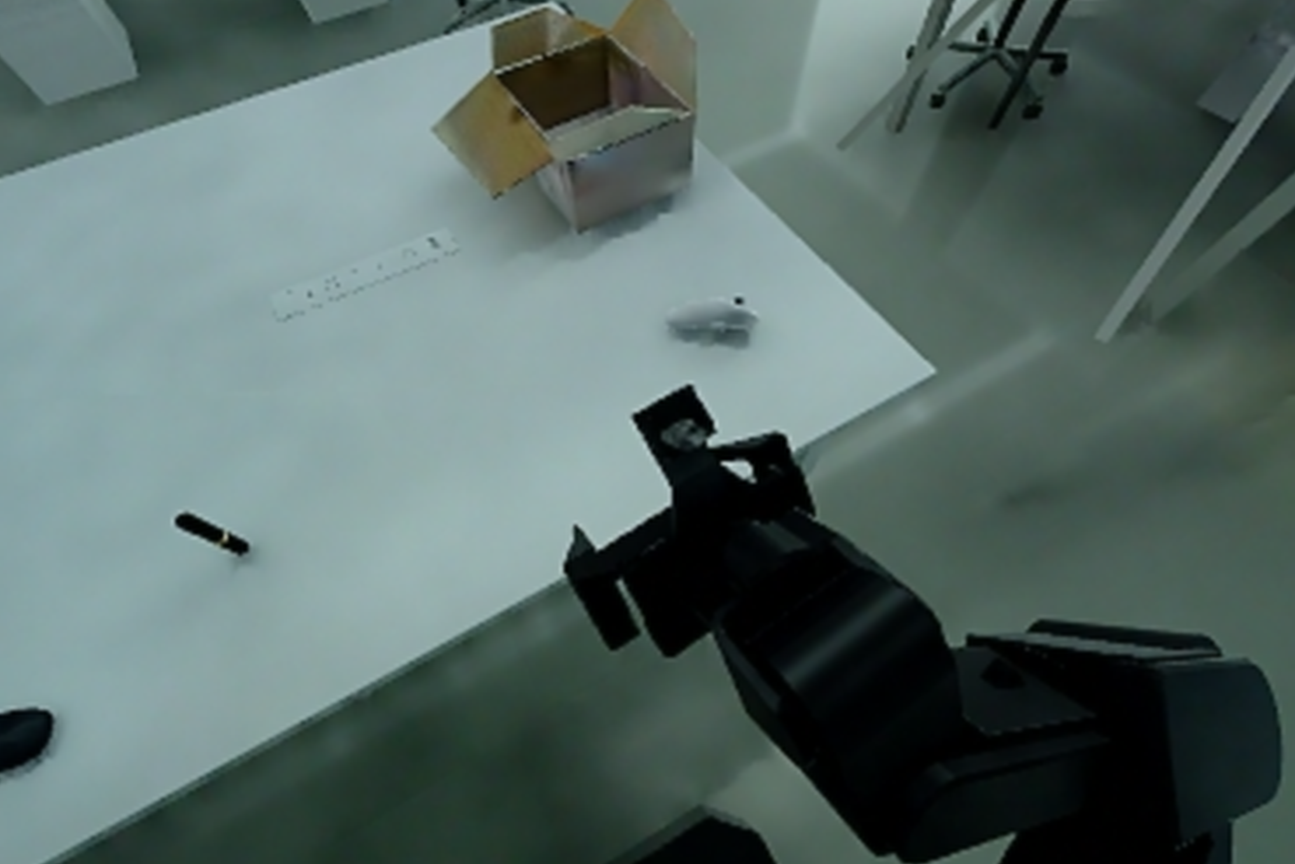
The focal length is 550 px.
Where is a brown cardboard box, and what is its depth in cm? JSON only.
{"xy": [600, 89], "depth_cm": 100.8}
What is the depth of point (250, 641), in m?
0.612
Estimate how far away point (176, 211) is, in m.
0.956
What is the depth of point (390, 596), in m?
0.629
